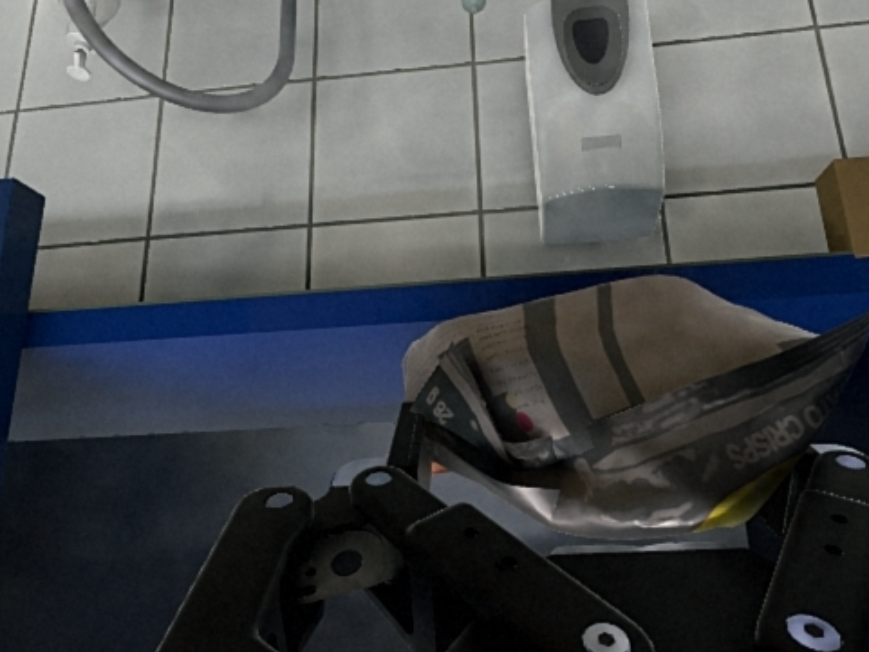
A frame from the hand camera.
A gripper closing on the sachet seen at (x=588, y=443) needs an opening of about 0.064 m.
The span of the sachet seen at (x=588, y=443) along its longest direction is 0.099 m.
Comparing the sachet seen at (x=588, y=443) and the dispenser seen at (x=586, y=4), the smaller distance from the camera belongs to the sachet.
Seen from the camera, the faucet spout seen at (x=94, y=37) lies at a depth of 0.519 m.
